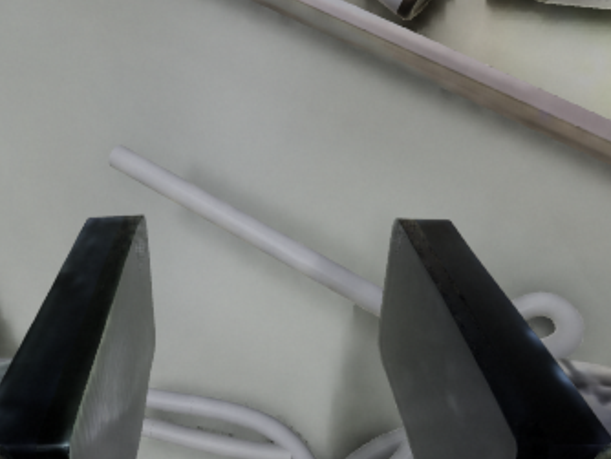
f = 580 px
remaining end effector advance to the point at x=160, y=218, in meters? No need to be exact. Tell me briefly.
The point at x=160, y=218: 0.13 metres.
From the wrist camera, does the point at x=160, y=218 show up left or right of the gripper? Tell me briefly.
Left.
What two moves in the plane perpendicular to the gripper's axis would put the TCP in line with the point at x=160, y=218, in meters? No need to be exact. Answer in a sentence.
Shift 0.03 metres left and 0.06 metres down.
